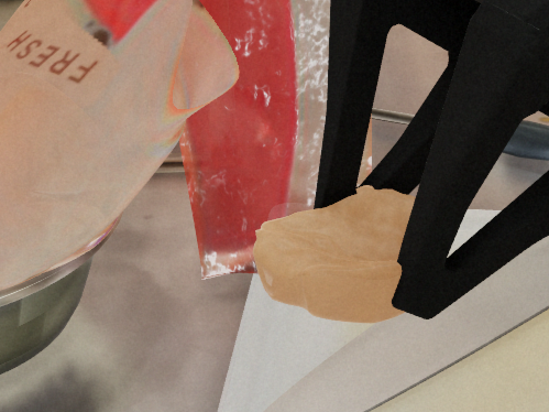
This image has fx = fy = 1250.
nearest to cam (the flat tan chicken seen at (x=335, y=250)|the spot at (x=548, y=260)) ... The flat tan chicken seen at (x=335, y=250)
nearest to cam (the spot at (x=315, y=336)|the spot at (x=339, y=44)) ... The spot at (x=339, y=44)
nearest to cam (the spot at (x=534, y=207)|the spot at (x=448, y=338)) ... The spot at (x=534, y=207)
